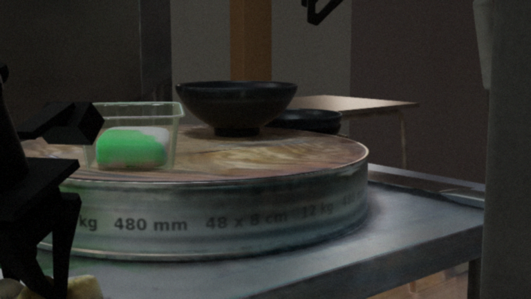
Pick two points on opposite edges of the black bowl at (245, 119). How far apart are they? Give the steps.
True span ≈ 13.9 cm
Edges: (187, 109), (285, 109)
Span in the image = 285 − 187 = 98 px
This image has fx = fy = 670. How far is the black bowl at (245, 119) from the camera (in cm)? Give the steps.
Depth = focal length × true span / span in the image = 670 × 13.9 / 98 = 95.0 cm
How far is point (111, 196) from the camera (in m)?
0.66
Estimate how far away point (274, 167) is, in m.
0.73
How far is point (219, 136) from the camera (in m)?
0.98
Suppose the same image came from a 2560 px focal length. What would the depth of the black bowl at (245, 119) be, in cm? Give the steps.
Depth = focal length × true span / span in the image = 2560 × 13.9 / 98 = 363.1 cm
